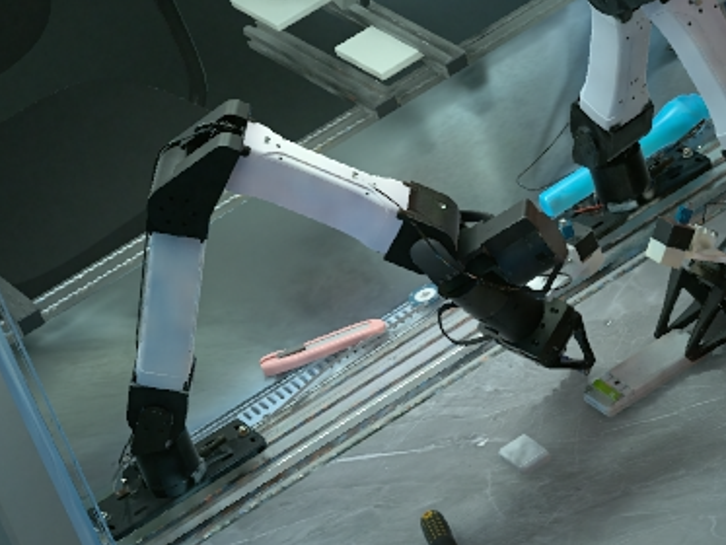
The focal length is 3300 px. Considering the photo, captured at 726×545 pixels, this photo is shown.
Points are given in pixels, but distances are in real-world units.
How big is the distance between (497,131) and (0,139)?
4.129ft

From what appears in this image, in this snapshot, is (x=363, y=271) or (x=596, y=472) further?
(x=363, y=271)

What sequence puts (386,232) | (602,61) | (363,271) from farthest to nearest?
(363,271)
(602,61)
(386,232)

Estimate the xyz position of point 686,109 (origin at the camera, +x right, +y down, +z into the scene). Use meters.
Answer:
(0.370, -0.186, 3.780)

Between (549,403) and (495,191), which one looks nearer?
(549,403)

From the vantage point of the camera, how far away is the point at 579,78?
399.3 cm

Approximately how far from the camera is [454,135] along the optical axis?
13.037 ft

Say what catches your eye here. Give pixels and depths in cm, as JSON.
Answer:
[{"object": "white remote control", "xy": [654, 355], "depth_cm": 344.4}]

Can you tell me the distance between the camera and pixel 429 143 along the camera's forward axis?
397.7 cm

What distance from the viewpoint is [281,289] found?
3813mm

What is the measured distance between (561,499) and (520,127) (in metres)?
0.74

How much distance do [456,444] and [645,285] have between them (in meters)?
0.30

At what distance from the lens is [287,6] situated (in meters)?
4.30

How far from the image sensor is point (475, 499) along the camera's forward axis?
3365 millimetres

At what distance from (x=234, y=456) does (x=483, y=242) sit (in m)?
0.41

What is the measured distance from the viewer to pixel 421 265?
330.8 centimetres

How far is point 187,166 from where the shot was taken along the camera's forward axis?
3.26 m

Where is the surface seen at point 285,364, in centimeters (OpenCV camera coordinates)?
(-8.6, 10.3, 366.1)
